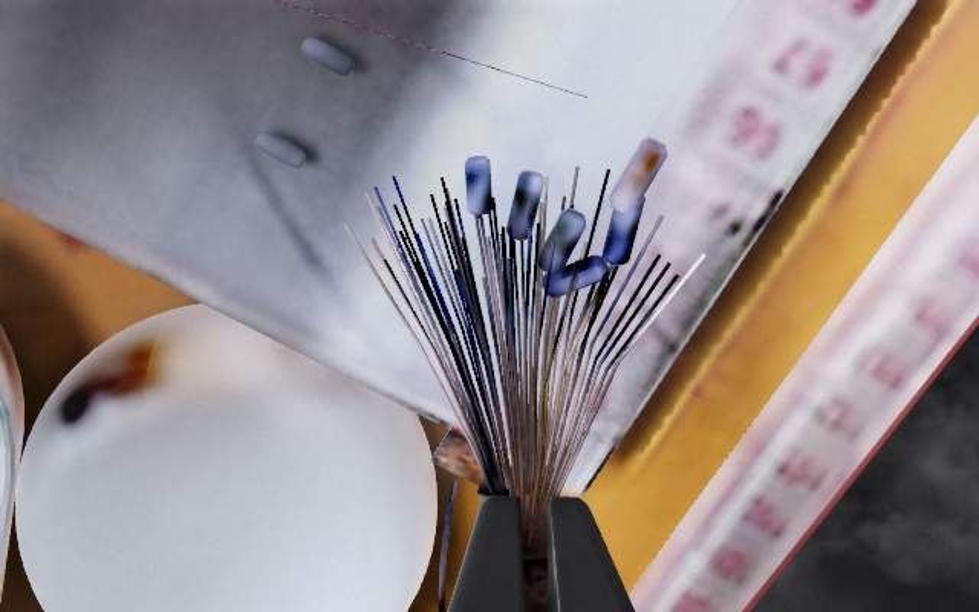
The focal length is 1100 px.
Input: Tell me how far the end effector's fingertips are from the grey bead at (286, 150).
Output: approximately 2.2 inches
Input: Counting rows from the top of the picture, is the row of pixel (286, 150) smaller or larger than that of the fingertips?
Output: smaller
